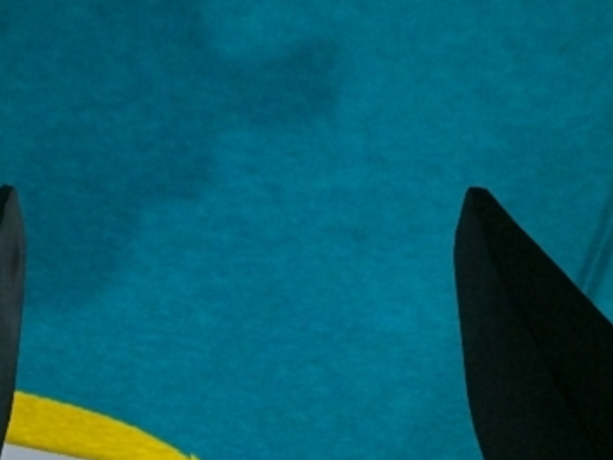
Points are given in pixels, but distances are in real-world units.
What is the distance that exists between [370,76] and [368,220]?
0.119 feet

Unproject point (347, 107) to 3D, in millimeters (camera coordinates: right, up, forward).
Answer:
(7, 22, 185)

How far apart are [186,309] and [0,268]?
0.137 meters

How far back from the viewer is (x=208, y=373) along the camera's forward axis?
24.7cm

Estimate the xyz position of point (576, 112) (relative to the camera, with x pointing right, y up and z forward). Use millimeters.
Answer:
(47, 21, 184)

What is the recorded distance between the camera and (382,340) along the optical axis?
0.234 m

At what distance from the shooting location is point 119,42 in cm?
17.5

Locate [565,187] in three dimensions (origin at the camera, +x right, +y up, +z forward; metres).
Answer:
(0.048, 0.008, 0.197)

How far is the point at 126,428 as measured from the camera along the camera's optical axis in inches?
10.50

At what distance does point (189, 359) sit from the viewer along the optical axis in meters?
0.244

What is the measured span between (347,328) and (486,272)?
5.43 inches

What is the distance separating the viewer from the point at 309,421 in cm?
26.0

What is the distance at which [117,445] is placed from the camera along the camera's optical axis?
27.3 cm

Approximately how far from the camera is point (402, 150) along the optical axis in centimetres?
19.2

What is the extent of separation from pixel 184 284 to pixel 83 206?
3.0cm

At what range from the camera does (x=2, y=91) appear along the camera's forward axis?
0.606ft
